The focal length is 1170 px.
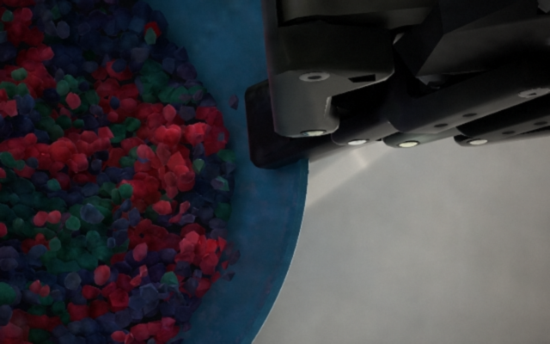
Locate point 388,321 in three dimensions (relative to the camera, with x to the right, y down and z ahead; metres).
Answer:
(0.037, 0.049, 0.385)

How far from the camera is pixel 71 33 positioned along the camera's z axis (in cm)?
33.7

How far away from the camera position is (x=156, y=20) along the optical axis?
1.111ft

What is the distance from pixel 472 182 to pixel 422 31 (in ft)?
0.630

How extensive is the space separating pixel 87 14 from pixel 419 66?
5.49 inches

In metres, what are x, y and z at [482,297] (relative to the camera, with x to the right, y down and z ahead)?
(0.070, 0.042, 0.395)

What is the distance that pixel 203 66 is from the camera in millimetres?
336

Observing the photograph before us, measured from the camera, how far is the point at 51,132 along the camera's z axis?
0.328 m

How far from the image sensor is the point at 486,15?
0.201m

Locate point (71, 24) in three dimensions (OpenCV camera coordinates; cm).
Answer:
(-5.8, -4.2, 33.6)

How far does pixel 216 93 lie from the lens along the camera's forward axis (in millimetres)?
334

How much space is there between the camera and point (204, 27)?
0.330 meters

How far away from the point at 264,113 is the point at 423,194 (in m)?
0.111

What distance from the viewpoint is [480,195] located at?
15.87 inches

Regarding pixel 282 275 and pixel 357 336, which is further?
pixel 357 336

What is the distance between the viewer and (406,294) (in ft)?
1.274

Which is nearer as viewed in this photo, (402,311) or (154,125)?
(154,125)

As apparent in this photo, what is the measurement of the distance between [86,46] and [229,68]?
44 mm

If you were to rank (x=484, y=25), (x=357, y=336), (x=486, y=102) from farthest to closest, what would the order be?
(x=357, y=336), (x=486, y=102), (x=484, y=25)

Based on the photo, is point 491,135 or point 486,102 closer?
point 486,102

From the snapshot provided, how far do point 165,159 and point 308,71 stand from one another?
0.113m

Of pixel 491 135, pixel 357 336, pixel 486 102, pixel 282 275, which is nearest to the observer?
pixel 486 102
